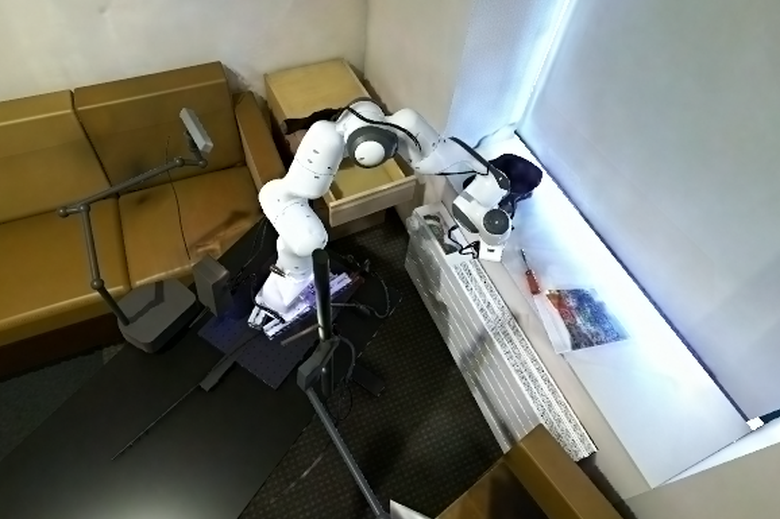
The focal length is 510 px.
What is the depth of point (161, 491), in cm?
133.1
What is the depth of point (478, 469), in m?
2.115
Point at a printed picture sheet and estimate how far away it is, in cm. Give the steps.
Location: (583, 328)
Opposite edges: (575, 288), (587, 347)
Size in pixels = sqrt((587 - 575)^2 + (347 - 288)^2) = 60 px
True size ≈ 20.8 cm
Depth = focal length * true size / size in pixels = 510 * 20.8 / 60 = 176.8 cm
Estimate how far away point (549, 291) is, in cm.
174.1
